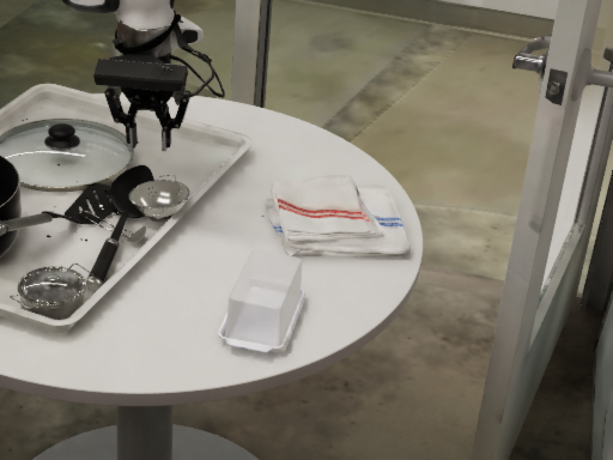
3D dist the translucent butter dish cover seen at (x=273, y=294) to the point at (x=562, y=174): 0.69 m.
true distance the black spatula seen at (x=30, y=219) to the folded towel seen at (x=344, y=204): 0.51 m.
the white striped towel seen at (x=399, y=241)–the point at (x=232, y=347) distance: 0.38 m.
